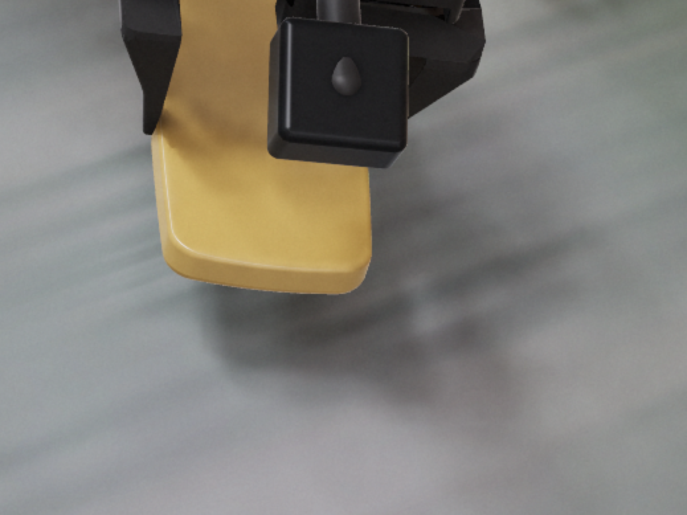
Tell me how far into the scene the surface at (x=344, y=490) sits, measured from the camera.
A: 961 mm
B: 613 mm
A
how far away is the surface at (x=336, y=352) from the camera in this shot
A: 1006 mm
B: 1690 mm
C: 598 mm
A
Is the camera more than 400 mm away from the surface at (x=366, y=68)?
A: No
B: Yes
B
Distance of the surface at (x=620, y=328) from the lens?
A: 1045 mm
B: 692 mm
A
Could you tell me how far apart the surface at (x=610, y=434) and the surface at (x=196, y=294) really are?
A: 265 mm
B: 161 mm
B
What depth does the camera see the surface at (x=196, y=294) at?
A: 1011 mm
B: 513 mm
C: 260 mm
D: 132 mm
A
